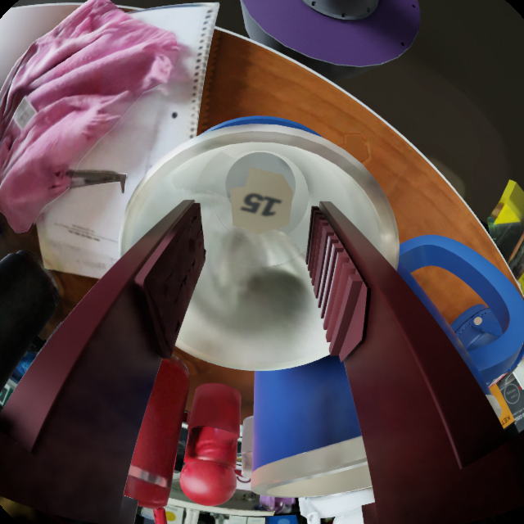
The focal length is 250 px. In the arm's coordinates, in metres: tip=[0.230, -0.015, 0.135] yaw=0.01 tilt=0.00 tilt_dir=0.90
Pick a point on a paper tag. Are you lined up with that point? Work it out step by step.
Paper tag: at (249, 203)
Spot straight below the gripper: (258, 201)
Gap right in the image ≈ -0.004 m
Gap up in the image ≈ -0.001 m
Image right, in the arm's axes = (cos(yaw), sin(yaw)) = (cos(0.01), sin(0.01)) = (1.000, 0.010)
Image up, in the arm's axes = (-sin(yaw), cos(yaw)) = (-0.010, 1.000)
Move = gap right · image right + gap up · image up = -0.004 · (1.000, 0.010) + (-0.001) · (-0.010, 1.000) = (-0.004, -0.001) m
Goal = tip + move = (0.230, -0.015) + (-0.004, -0.001) = (0.226, -0.016) m
Distance to move = √((-0.004)² + (-0.001)²) = 0.004 m
Lined up (within 0.02 m)? 0.004 < 0.02, so yes
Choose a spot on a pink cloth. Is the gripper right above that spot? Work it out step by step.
Pink cloth: at (48, 84)
Spot straight below the gripper: (258, 201)
Gap right in the image ≈ -0.202 m
Gap up in the image ≈ 0.110 m
Image right, in the arm's axes = (cos(yaw), sin(yaw)) = (cos(0.01), sin(0.01)) = (1.000, 0.010)
Image up, in the arm's axes = (-sin(yaw), cos(yaw)) = (-0.010, 1.000)
Move = gap right · image right + gap up · image up = -0.202 · (1.000, 0.010) + 0.110 · (-0.010, 1.000) = (-0.203, 0.108) m
Goal = tip + move = (0.230, -0.015) + (-0.203, 0.108) = (0.027, 0.093) m
Distance to move = √((-0.203)² + 0.108²) = 0.230 m
Lined up (within 0.02 m)? 0.230 ≥ 0.02, so no
